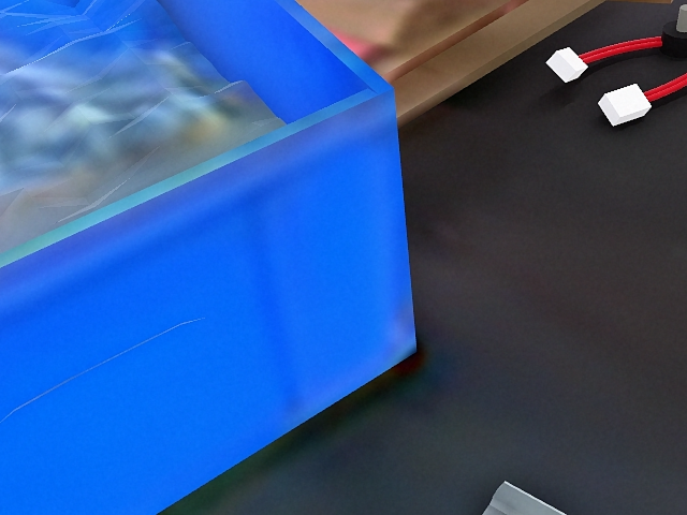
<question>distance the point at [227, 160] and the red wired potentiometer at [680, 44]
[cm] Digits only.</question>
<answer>24.4</answer>
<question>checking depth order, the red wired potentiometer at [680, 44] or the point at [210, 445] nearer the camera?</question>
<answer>point at [210, 445]</answer>
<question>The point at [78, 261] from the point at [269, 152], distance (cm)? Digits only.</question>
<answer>4.2</answer>
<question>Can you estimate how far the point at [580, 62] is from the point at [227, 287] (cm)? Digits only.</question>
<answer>19.9</answer>
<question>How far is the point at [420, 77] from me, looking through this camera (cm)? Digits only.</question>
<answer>31.8</answer>
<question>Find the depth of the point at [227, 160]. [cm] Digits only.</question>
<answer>15.2</answer>
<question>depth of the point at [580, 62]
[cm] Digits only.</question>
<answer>30.5</answer>
